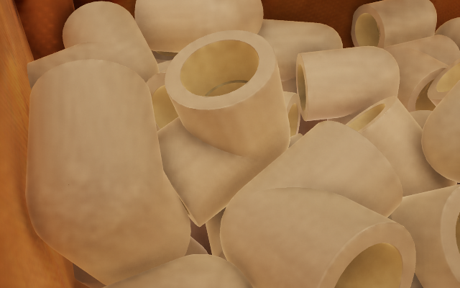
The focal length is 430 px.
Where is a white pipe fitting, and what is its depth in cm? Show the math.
Pixel: (107, 216)
Opposite edges: (25, 193), (160, 151)
Size in pixels = √((160 − 25)² + (193 − 151)²) = 141 px
Actual size ≈ 3.2 cm
Distance = focal length × actual size ÷ size in pixels = 430 × 3.2 ÷ 141 = 9.8 cm
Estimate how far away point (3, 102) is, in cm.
10.5
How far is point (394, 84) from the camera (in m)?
0.201
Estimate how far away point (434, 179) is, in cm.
15.7
